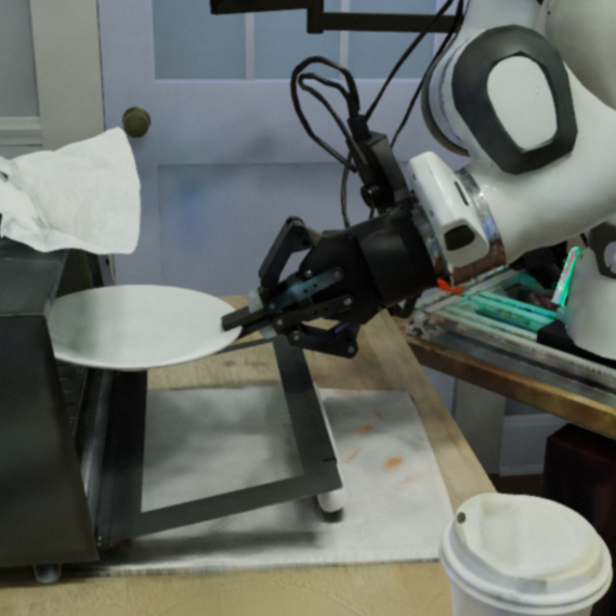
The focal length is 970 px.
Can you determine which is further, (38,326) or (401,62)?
(401,62)

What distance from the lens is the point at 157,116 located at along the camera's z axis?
6.724 feet

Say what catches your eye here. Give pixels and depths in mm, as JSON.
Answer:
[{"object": "white plate", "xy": [143, 324], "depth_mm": 821}, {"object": "white towel", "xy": [80, 184], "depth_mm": 761}, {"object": "white cup lid", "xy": [505, 572], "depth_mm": 503}]

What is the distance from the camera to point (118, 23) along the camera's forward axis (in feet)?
6.46

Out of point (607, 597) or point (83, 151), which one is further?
point (607, 597)

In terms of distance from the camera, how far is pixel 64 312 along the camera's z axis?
0.82 m

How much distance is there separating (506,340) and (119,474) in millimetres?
522

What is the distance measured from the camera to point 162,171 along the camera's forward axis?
2.11m

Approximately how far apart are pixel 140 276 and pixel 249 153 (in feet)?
1.22

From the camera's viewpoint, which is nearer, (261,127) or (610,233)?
(610,233)

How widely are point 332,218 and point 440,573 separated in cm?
155.8

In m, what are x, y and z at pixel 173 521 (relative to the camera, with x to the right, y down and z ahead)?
(-0.095, 0.151, 0.688)

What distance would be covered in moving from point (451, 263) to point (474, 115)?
11.3cm

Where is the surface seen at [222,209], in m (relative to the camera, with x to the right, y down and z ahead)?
(-0.190, -0.219, 2.159)

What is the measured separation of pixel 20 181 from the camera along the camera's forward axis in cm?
74.9

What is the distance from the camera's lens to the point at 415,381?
981 millimetres

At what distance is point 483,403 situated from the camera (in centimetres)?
241.6

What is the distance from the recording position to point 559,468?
1.10 m
